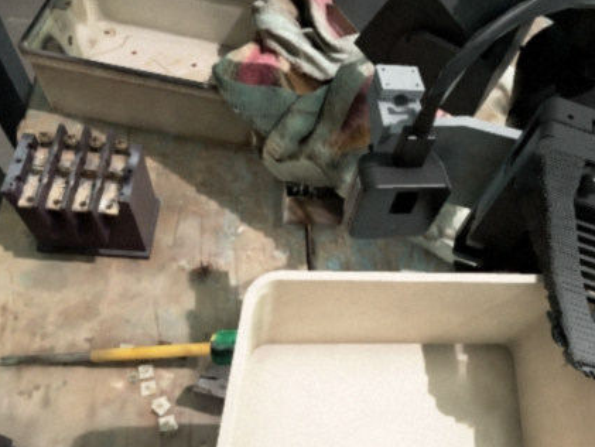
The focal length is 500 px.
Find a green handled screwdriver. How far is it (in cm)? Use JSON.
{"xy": [224, 354], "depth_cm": 32.4}
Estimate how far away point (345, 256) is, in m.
0.421
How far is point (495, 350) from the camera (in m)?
0.230
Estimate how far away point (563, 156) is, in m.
0.179
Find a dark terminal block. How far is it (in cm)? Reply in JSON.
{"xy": [92, 217], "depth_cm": 32.7}
